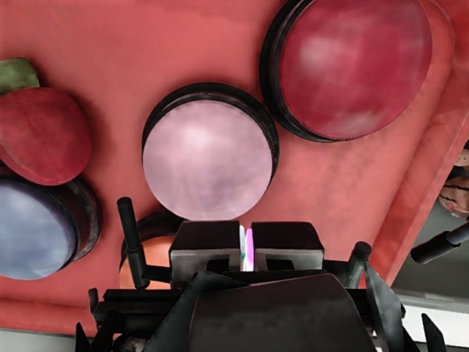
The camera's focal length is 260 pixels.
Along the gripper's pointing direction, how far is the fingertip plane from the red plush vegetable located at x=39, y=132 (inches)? 0.6 inches
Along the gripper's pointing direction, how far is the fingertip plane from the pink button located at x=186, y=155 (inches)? 0.7 inches
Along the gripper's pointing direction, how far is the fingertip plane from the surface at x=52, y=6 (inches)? 2.3 inches
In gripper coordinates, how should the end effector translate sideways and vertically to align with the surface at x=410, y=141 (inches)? right 4.4 inches, up 1.2 inches
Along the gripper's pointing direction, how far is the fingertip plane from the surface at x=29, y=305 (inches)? 2.3 inches
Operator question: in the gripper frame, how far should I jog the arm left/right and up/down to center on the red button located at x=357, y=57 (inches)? right 2.0 inches, up 3.2 inches
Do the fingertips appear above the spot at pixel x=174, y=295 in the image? yes
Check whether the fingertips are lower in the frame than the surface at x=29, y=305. no
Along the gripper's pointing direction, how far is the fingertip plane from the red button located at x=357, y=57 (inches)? 0.7 inches
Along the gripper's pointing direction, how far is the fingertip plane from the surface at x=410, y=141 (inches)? 2.3 inches
